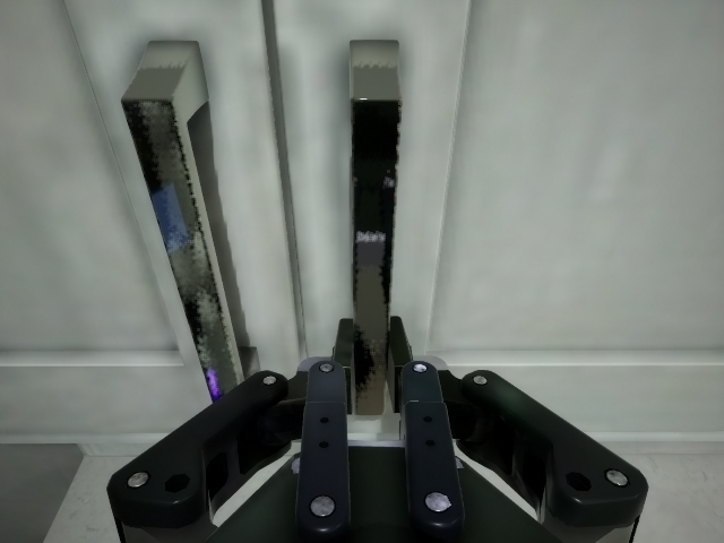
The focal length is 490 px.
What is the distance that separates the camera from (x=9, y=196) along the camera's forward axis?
189 millimetres

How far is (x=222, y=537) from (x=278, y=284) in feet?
0.365

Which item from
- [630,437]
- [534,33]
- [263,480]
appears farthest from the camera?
[263,480]

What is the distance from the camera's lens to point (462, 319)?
231 mm

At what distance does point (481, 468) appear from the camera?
821 mm

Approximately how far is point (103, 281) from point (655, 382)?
269 millimetres

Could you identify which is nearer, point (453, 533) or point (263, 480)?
point (453, 533)

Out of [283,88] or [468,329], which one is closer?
[283,88]

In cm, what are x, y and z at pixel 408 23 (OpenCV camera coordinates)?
(1.4, -7.3, 14.3)

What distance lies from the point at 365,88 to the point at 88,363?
0.196 metres

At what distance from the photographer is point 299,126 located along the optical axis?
0.162 metres

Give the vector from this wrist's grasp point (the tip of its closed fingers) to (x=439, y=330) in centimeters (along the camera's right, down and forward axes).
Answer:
(3.4, 0.0, 2.7)

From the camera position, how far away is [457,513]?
106 millimetres

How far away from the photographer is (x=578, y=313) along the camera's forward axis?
22.9cm

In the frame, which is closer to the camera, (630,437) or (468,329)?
(468,329)

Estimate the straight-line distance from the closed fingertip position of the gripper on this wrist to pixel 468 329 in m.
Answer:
0.055

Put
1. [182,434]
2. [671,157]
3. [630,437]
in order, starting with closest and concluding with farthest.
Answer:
[182,434]
[671,157]
[630,437]

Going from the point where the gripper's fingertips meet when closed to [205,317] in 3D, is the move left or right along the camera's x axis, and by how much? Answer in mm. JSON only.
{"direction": "left", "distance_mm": 59}

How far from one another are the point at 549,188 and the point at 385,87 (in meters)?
0.089

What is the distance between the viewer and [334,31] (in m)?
0.144

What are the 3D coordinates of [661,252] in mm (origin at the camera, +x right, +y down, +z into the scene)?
(127, -8, 207)

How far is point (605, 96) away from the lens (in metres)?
0.166

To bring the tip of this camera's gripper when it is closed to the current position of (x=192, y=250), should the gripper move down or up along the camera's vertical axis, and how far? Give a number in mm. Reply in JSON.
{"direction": "up", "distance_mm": 36}

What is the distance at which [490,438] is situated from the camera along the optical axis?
6.49 inches

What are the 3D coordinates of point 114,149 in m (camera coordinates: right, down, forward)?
(-0.085, -0.042, 0.167)

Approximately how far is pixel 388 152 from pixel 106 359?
0.185 m

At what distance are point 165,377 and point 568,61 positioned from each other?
0.220m
